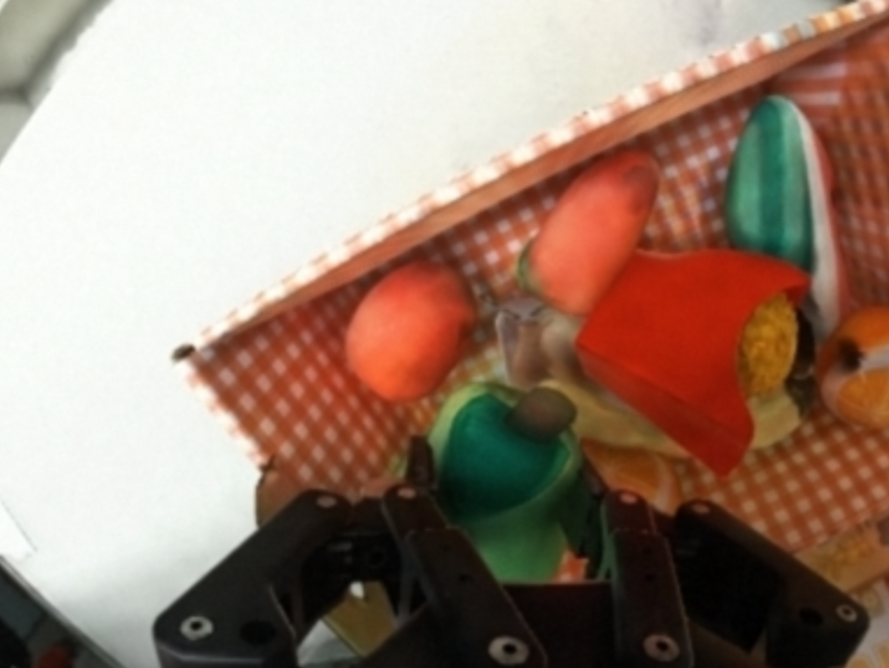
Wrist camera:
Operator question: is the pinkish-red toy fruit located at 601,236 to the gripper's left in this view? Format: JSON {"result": false}
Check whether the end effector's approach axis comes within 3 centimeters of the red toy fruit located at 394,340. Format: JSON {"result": false}
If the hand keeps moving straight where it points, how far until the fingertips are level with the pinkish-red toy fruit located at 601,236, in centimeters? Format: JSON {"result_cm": 1.5}
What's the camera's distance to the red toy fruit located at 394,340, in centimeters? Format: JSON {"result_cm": 18.7}
